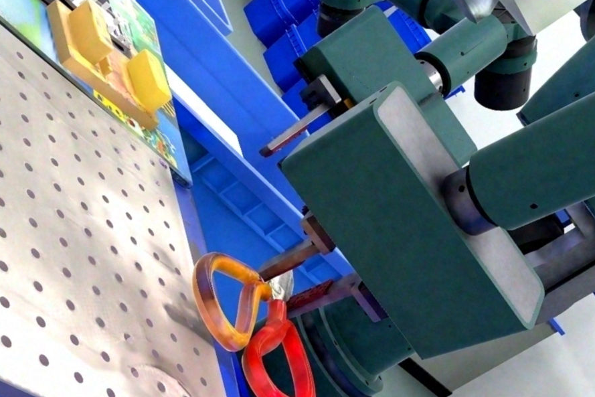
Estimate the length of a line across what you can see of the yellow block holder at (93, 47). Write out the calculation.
Real size ≈ 12.1 cm
Edge pixels: (46, 7), (161, 106)
Size in pixels = √((161 − 46)² + (106 − 7)²) = 152 px
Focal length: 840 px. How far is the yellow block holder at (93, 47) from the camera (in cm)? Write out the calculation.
Depth = focal length × real size / size in pixels = 840 × 12.1 / 152 = 66.9 cm
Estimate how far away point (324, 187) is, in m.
0.477
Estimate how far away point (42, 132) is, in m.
0.550
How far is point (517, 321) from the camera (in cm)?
46.2
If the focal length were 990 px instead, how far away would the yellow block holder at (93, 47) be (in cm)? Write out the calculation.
Depth = focal length × real size / size in pixels = 990 × 12.1 / 152 = 78.8 cm
